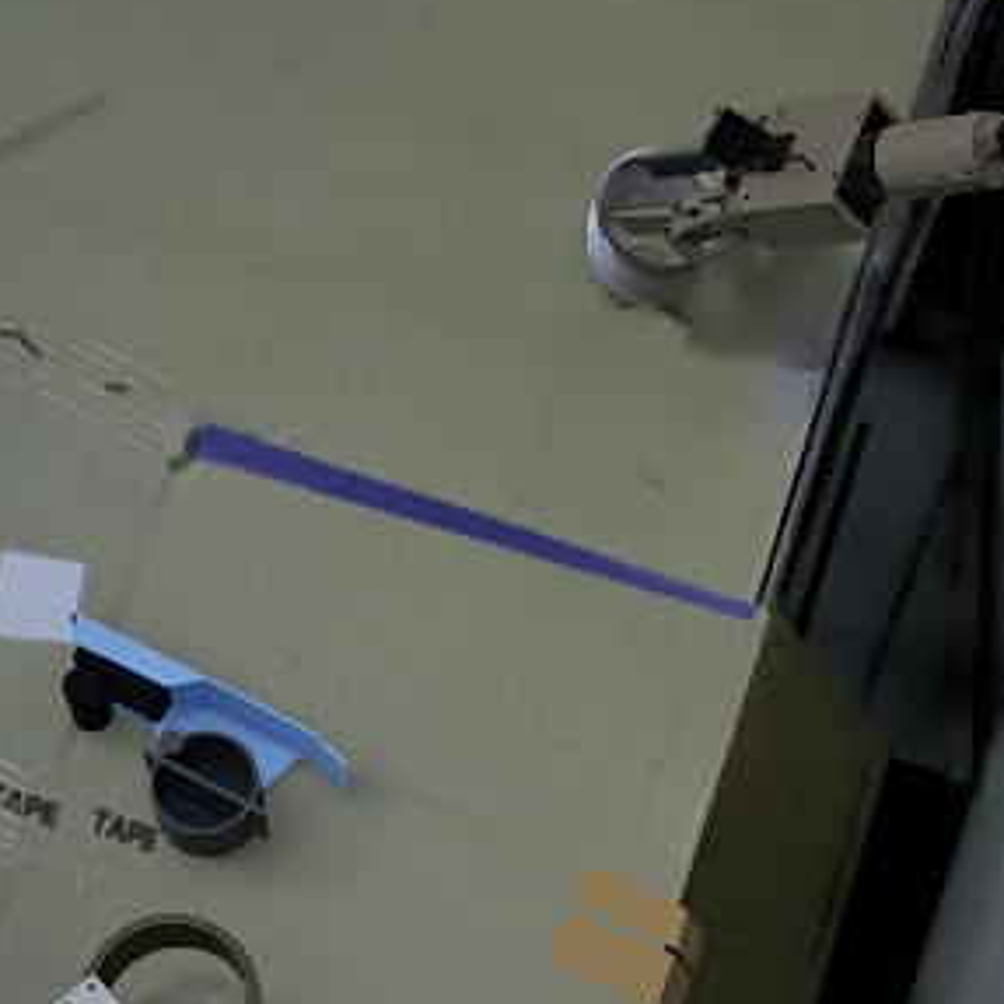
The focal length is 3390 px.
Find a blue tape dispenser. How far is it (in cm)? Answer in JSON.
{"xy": [197, 771], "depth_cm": 208.1}
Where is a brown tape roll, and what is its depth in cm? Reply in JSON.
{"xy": [124, 953], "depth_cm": 192.9}
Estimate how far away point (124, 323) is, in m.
2.21
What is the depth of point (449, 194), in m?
2.26
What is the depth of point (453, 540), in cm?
215.8
